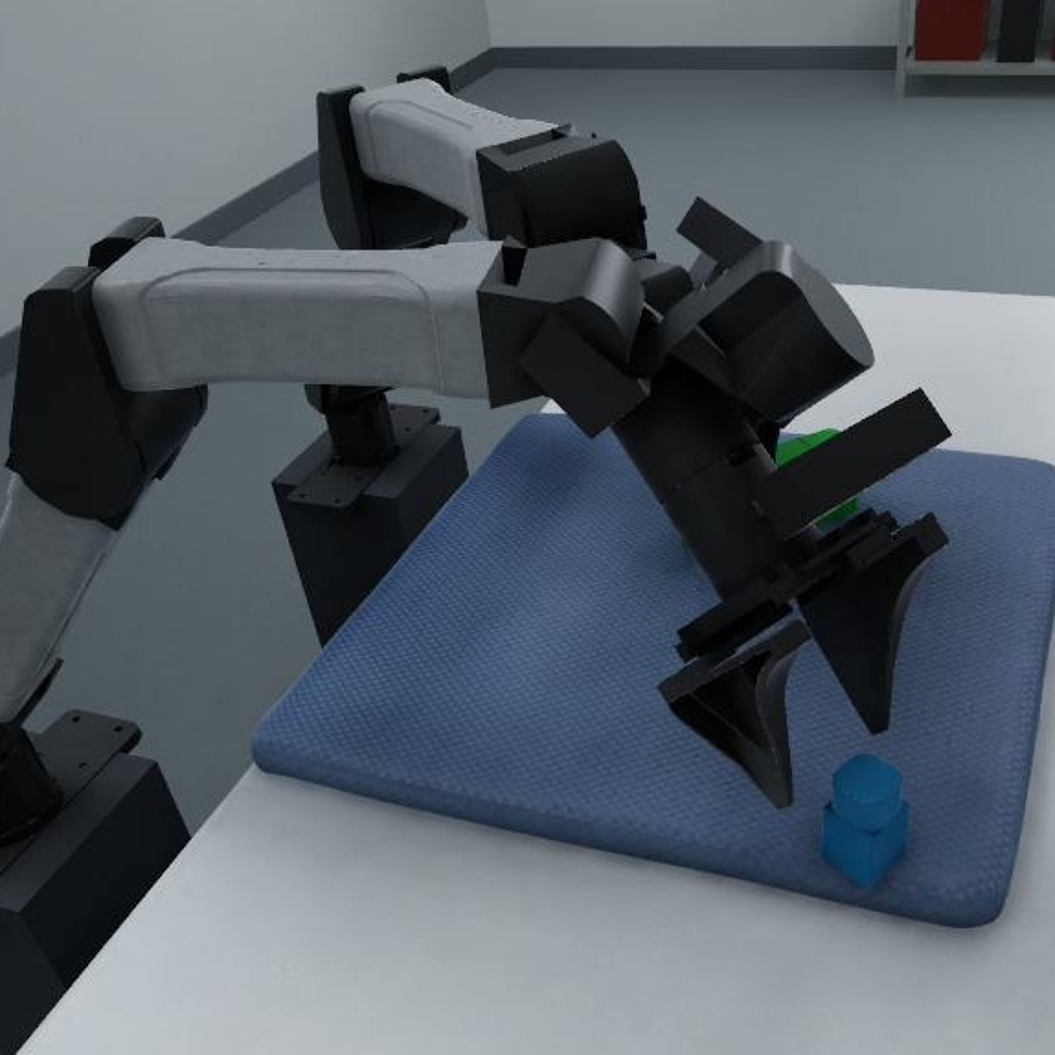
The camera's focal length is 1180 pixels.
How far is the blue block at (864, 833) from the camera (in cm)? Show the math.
Actual size ≈ 6.7 cm
Endpoints: (861, 883), (869, 755)
Size in the image = √((869 − 861)² + (883 − 755)²) = 128 px
Distance = focal length × actual size ÷ size in the image = 1180 × 6.7 ÷ 128 = 61.8 cm
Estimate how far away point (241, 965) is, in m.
0.622
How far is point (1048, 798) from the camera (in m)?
0.668
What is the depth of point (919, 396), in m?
0.506
